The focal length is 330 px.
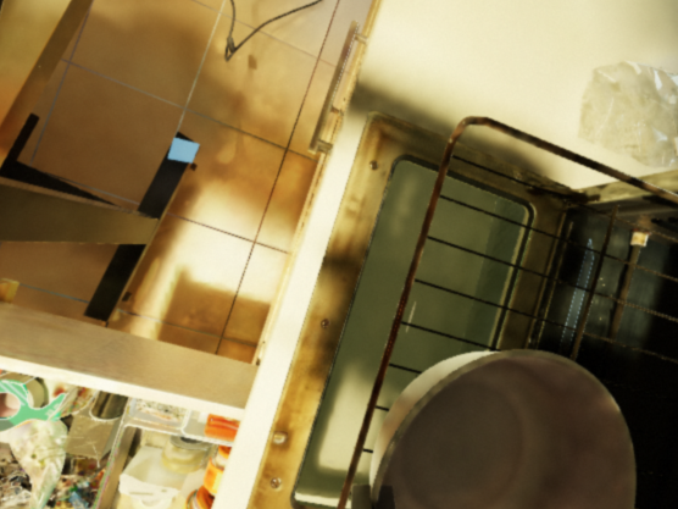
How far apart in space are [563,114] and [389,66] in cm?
21.0

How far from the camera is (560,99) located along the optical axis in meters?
0.367

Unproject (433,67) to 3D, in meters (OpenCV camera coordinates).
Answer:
(0.099, -0.193, 0.343)

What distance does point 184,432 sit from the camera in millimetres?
456

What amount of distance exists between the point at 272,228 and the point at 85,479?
34.04 inches

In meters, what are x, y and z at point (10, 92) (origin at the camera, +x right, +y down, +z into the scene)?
(-0.387, -0.192, 0.423)

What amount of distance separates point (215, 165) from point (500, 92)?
3.433 feet

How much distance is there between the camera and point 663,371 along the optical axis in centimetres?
31.4

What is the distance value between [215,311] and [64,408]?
2.560 feet

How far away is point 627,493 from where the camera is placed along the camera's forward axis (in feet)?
0.435

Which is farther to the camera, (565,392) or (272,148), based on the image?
(272,148)

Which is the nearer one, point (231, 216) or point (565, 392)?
point (565, 392)

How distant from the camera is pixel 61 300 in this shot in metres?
1.134

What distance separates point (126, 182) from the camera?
3.798 ft

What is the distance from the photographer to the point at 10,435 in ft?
1.423

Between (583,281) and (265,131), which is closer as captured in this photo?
(583,281)

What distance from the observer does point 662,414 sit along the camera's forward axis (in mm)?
315
